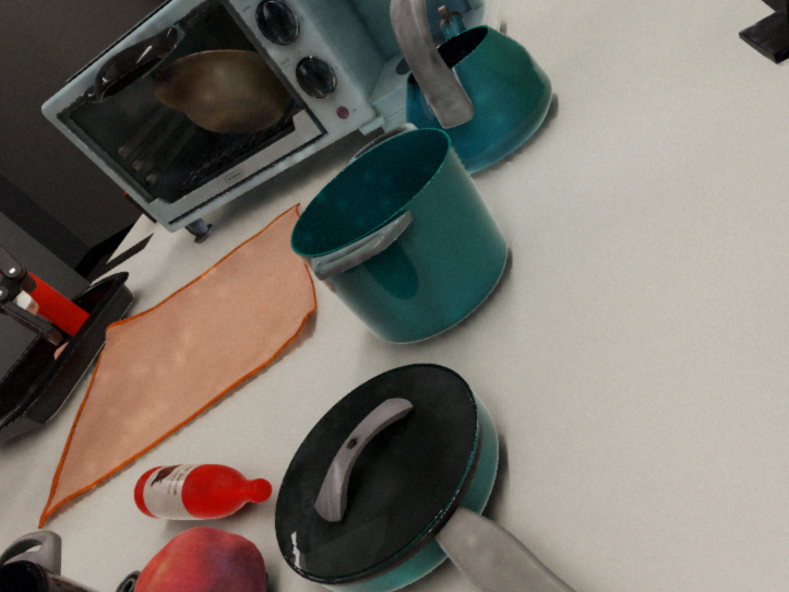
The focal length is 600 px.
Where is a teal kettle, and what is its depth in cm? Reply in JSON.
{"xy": [487, 86], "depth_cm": 44.0}
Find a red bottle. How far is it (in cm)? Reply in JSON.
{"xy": [157, 497], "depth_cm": 35.3}
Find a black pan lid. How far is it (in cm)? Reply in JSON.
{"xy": [359, 497], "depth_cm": 26.0}
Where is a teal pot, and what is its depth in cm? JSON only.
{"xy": [370, 225], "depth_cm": 41.3}
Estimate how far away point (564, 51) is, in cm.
55.2
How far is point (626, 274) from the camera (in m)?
0.314
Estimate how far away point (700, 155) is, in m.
0.348
